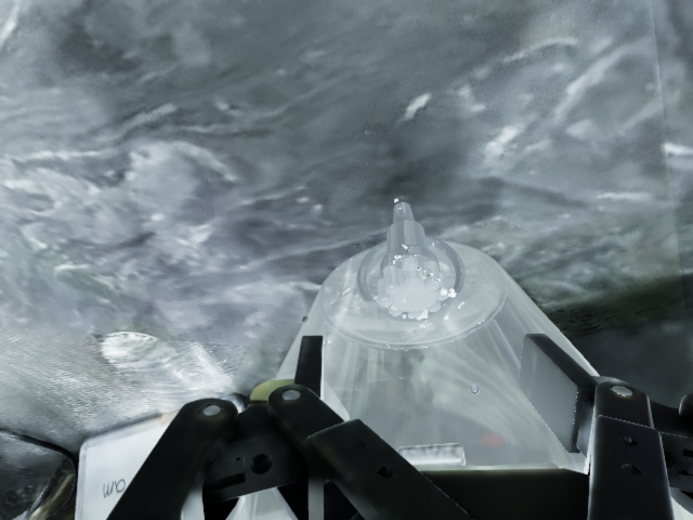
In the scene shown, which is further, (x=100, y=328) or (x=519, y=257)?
(x=100, y=328)

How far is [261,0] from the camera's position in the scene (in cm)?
20.4

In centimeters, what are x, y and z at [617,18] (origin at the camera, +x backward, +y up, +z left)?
(-21.2, 11.1, -12.5)

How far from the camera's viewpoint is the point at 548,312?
400 millimetres

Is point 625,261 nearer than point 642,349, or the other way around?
point 625,261

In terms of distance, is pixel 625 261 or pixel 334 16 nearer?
pixel 334 16

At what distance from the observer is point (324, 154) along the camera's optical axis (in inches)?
10.58

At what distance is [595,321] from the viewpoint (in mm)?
411

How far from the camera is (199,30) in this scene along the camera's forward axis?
214 millimetres

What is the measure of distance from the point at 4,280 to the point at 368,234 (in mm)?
284

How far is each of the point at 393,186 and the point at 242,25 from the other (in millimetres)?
125

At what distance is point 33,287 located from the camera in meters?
0.36

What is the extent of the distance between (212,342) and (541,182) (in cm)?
31.4

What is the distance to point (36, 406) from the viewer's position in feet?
1.78

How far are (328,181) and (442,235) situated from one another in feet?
0.30

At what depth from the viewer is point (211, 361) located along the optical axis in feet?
1.51

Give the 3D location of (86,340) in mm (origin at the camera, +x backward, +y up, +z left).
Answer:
(-427, -75, 242)

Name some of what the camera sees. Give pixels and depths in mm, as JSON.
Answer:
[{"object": "black cord", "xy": [76, 466], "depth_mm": 678}]
